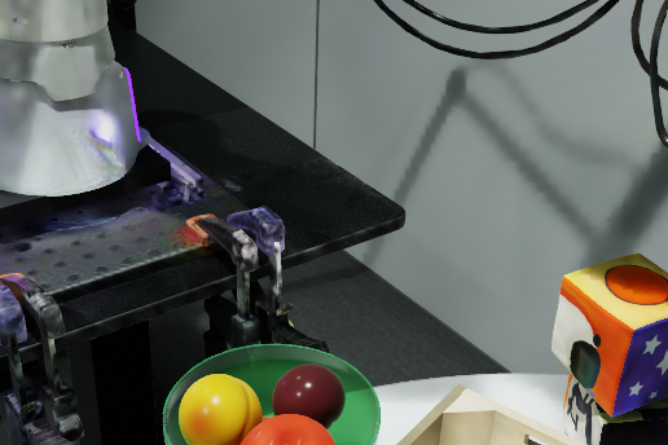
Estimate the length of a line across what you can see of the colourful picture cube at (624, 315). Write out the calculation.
Physical size ≈ 10.9 cm
Opposite edges: (604, 261), (657, 399)
Size in pixels = sqrt((657 - 604)^2 + (399 - 261)^2) = 148 px
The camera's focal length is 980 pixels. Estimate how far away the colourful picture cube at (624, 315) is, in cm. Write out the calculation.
Distance = focal length * physical size / size in pixels = 980 * 10.9 / 148 = 72.2 cm
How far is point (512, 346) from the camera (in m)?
2.005
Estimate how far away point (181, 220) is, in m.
0.943
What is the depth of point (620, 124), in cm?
162.3
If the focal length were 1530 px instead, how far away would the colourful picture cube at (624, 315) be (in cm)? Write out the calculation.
Distance = focal length * physical size / size in pixels = 1530 * 10.9 / 148 = 112.7 cm
